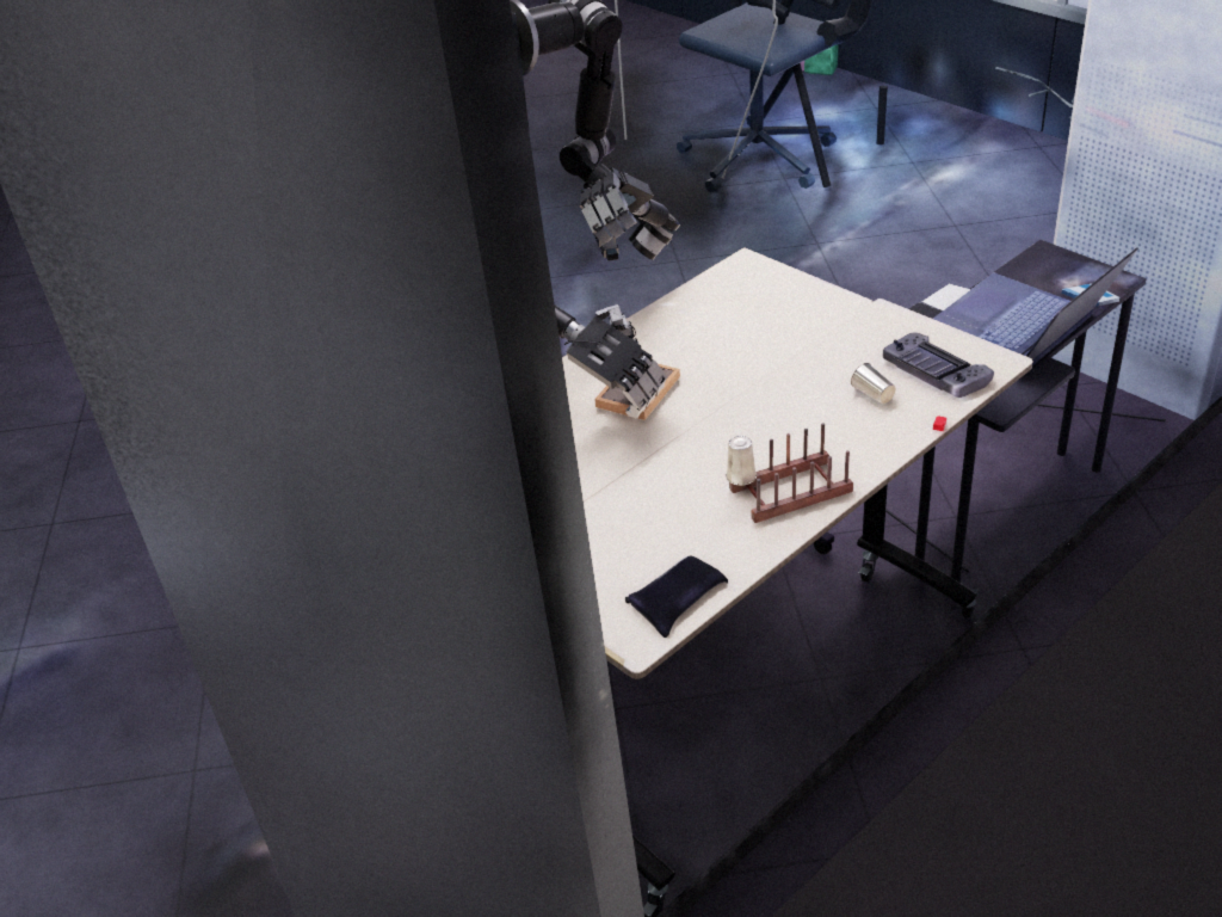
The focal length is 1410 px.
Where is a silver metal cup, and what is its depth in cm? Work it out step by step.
Position in the image: (744, 448)
Edges: (741, 436), (741, 485)
Size in pixels = 485 − 436 = 49 px
Actual size ≈ 9.9 cm
Distance from the camera = focal length × actual size ÷ size in pixels = 1410 × 9.9 ÷ 49 = 284.9 cm
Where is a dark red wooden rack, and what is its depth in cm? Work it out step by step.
Position in the image: (788, 504)
Edges: (731, 491), (849, 453)
Size in pixels = √((849 − 731)² + (491 − 453)²) = 124 px
Actual size ≈ 24.3 cm
Distance from the camera = focal length × actual size ÷ size in pixels = 1410 × 24.3 ÷ 124 = 276.3 cm
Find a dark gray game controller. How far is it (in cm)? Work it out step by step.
Position in the image: (939, 362)
Edges: (893, 342), (984, 387)
Size in pixels = √((984 − 893)² + (387 − 342)²) = 102 px
Actual size ≈ 21.9 cm
Distance from the camera = focal length × actual size ÷ size in pixels = 1410 × 21.9 ÷ 102 = 302.7 cm
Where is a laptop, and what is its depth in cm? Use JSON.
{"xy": [1025, 332], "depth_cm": 340.4}
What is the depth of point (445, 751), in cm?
240.7
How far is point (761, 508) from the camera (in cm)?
271.9
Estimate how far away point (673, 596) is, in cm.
254.7
